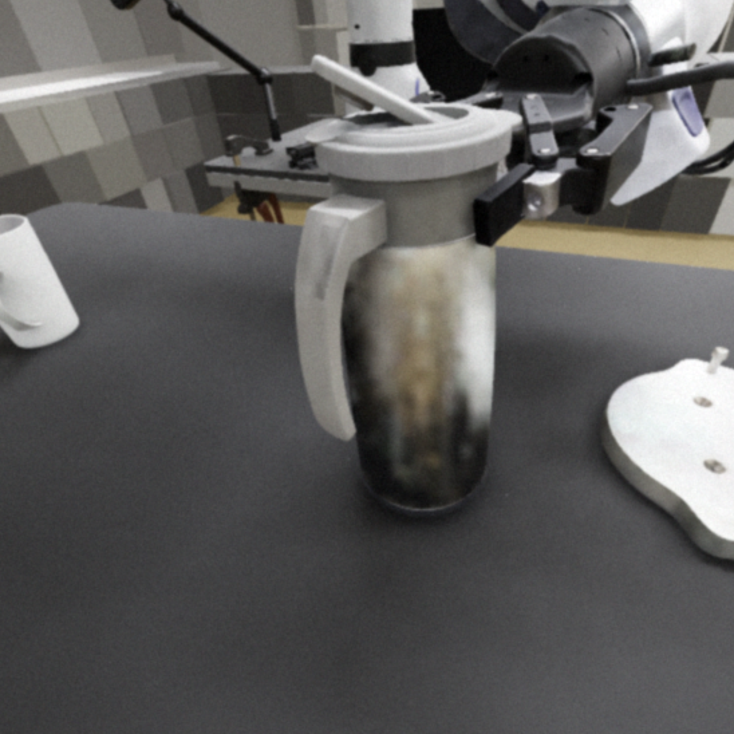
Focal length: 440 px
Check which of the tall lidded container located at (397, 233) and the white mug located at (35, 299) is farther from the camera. white mug
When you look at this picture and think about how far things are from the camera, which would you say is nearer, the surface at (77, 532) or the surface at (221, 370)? surface at (77, 532)
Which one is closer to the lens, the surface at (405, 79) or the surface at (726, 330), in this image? surface at (726, 330)
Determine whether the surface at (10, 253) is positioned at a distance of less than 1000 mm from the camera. Yes
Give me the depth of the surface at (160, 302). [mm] 599
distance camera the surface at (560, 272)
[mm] 573
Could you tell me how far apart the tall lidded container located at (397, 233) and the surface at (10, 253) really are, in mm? 476
